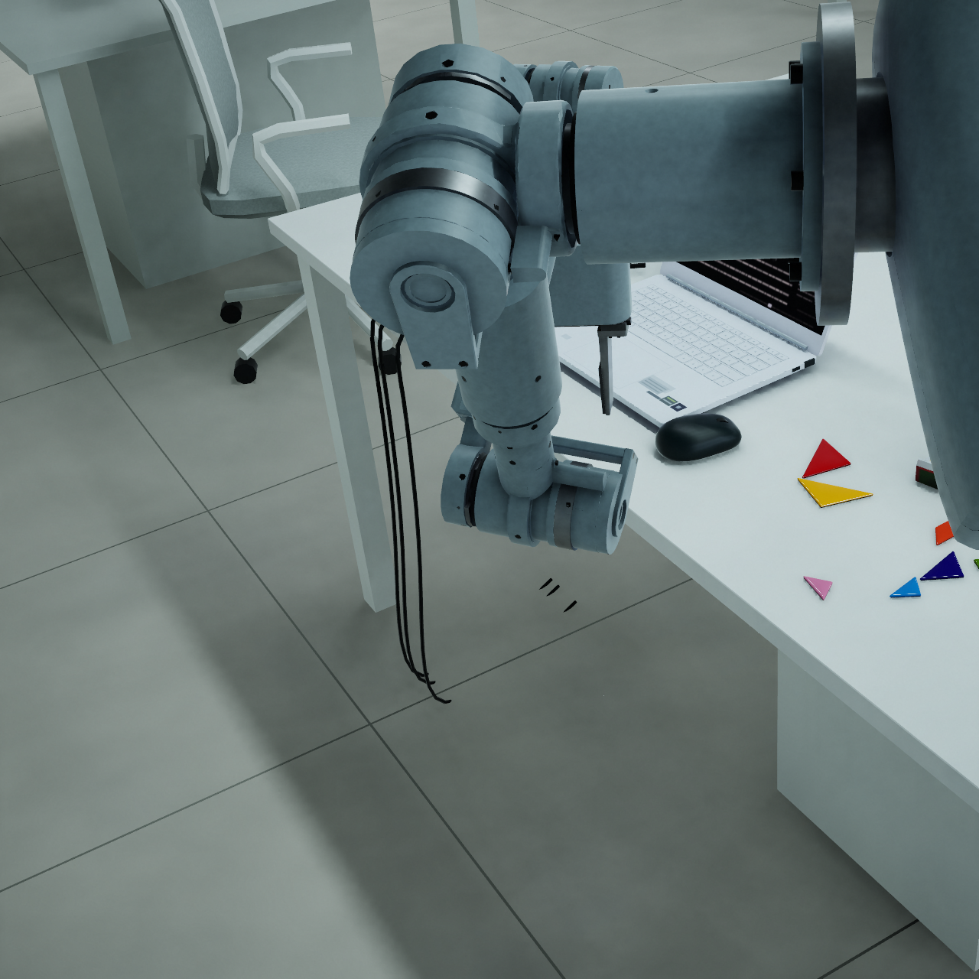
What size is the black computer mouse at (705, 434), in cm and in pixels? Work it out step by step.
Actual size ≈ 9.4 cm
Endpoints: (655, 445), (738, 428)
Size in pixels = sqrt((738 - 655)^2 + (445 - 428)^2) = 85 px
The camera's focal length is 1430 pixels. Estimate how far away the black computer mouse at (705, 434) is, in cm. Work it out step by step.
Distance from the camera = focal length * actual size / size in pixels = 1430 * 9.4 / 85 = 158.1 cm
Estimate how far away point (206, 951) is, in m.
2.011
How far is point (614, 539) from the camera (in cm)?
112.3
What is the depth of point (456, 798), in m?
2.208
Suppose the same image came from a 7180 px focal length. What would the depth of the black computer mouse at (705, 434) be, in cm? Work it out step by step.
Distance from the camera = focal length * actual size / size in pixels = 7180 * 9.4 / 85 = 794.0 cm
